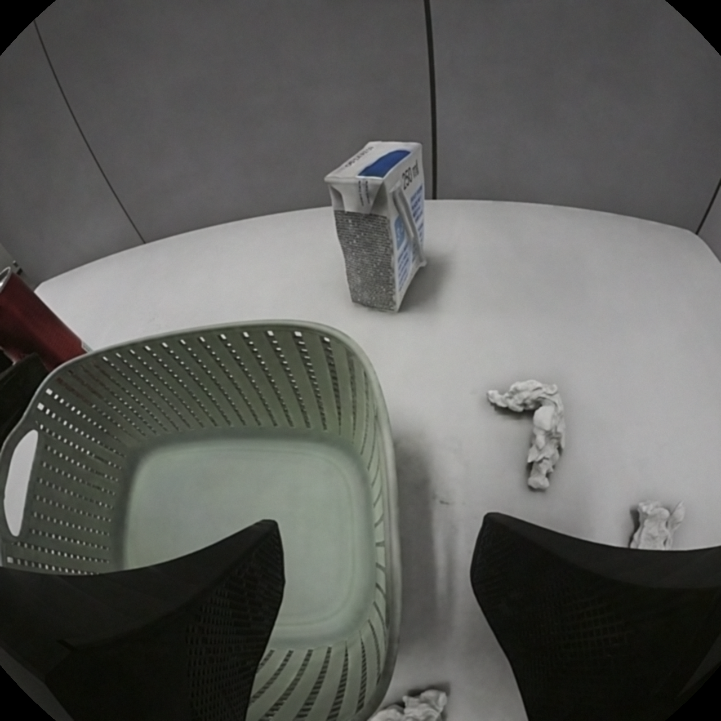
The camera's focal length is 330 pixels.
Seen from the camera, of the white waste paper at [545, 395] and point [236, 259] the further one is point [236, 259].
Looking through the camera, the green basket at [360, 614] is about 0.132 m away.
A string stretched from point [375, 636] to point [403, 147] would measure 0.258 m.
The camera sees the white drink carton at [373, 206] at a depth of 0.168 m.
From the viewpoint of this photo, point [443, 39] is 0.175 m away.
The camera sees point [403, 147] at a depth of 0.175 m.
